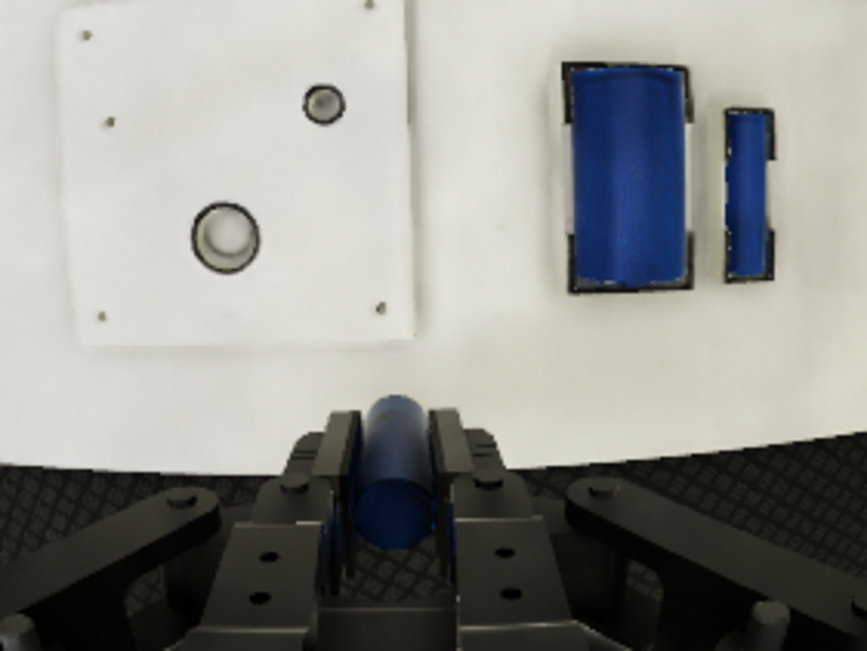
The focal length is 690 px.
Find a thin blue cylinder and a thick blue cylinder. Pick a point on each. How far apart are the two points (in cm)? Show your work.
Thin blue cylinder: at (748, 177), depth ≈ 19.3 cm
Thick blue cylinder: at (621, 109), depth ≈ 17.3 cm
Offset across the image ≈ 4.9 cm
Depth offset = 19.3 - 17.3 = 2.0 cm
Total distance = sqrt(offset across the image^2 + depth offset^2) = sqrt(4.9^2 + 2.0^2) = 5.3 cm
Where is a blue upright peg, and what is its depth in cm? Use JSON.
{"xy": [402, 501], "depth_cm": 12.4}
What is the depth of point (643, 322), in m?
0.22
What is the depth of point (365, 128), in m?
0.20
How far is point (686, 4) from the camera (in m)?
0.20
